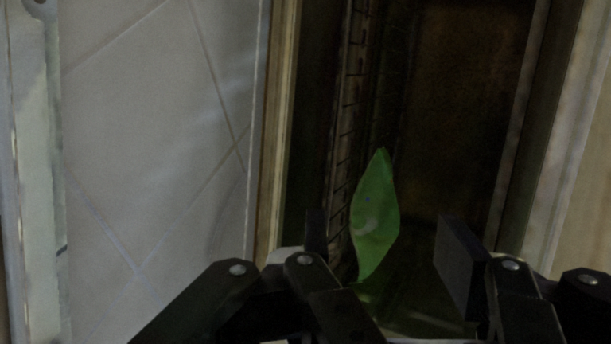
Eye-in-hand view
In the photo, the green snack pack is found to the right of the gripper.
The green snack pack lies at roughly 32.0cm from the camera.
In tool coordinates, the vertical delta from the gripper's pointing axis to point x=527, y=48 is 6.2cm up.
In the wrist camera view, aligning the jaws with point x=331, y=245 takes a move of 0.7cm left and 11.5cm down.
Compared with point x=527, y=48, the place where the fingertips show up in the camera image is lower.
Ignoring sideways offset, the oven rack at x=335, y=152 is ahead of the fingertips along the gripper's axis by 12.1cm.
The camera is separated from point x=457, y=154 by 45.2cm.
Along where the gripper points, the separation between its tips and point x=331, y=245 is 21.0cm.
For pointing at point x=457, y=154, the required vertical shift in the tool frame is down.
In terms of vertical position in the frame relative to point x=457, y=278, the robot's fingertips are further up.
